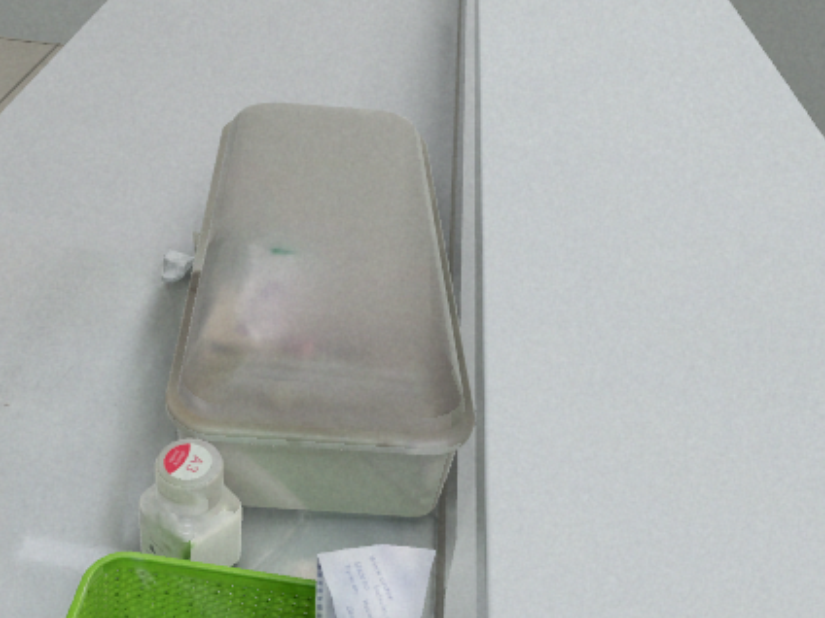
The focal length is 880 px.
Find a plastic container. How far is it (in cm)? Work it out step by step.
Pixel: (306, 208)
Endpoints: (184, 299), (457, 316)
Span in pixels = sqrt((457 - 184)^2 + (316 - 299)^2) = 274 px
Actual span: about 14.7 cm
Distance from the camera = focal length * actual span / span in pixels = 880 * 14.7 / 274 = 47.2 cm
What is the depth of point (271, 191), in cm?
52.5
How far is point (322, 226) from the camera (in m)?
0.498
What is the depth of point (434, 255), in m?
0.500
